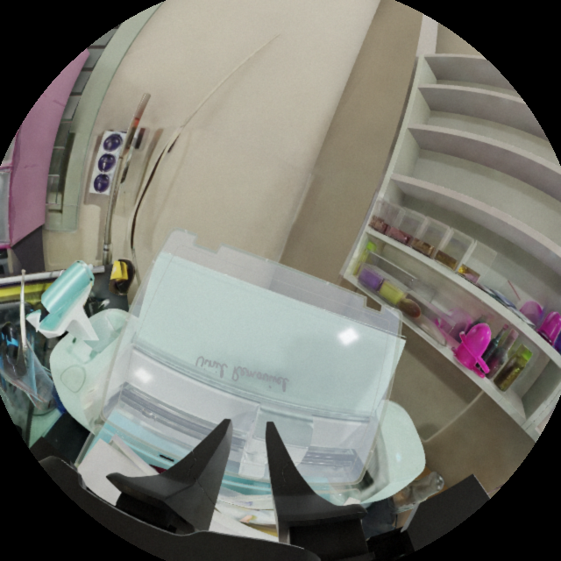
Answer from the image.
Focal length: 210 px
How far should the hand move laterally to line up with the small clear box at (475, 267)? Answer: 34.2 cm right.
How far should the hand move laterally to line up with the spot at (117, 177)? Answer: 26.5 cm left.
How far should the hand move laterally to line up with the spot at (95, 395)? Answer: 19.6 cm left.
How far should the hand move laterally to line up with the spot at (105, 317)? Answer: 24.2 cm left.
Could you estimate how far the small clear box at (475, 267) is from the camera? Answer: 23.8 cm.
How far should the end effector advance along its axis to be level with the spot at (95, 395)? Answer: 3.3 cm.
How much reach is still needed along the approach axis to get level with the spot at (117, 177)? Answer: 19.2 cm.
